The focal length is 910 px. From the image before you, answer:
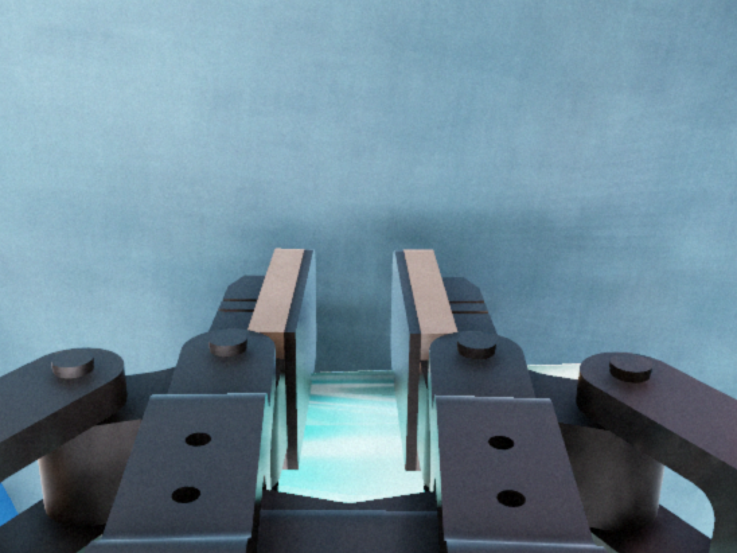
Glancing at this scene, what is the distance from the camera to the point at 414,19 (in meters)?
0.17

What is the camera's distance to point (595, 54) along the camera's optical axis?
6.96 inches

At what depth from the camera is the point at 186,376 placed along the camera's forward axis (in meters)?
0.11

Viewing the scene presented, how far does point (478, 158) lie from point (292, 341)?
78 millimetres

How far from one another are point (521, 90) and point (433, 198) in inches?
1.11

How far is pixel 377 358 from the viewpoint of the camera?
0.21 meters

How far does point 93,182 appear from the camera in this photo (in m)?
0.19

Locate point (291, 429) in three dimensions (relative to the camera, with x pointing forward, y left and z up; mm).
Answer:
(129, 11, -22)

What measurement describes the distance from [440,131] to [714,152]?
0.06 m

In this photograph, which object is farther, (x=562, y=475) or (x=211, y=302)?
(x=211, y=302)

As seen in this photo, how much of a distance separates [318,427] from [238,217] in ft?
0.17

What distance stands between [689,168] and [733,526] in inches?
4.35

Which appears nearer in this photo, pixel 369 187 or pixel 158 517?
pixel 158 517

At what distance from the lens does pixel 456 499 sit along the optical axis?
0.257 feet

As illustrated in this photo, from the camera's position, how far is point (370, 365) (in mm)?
211

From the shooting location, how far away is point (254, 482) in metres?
0.08

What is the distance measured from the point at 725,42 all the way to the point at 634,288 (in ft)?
0.18

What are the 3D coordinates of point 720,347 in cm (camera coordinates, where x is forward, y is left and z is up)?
(21.2, -8.1, -1.7)

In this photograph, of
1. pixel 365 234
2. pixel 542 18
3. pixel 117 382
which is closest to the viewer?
pixel 117 382

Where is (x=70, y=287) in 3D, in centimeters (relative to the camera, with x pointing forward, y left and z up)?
(19.9, 6.5, -0.2)

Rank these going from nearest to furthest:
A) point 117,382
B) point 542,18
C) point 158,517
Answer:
1. point 158,517
2. point 117,382
3. point 542,18

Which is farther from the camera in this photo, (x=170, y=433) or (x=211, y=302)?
(x=211, y=302)

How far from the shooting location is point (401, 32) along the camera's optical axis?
0.17 metres
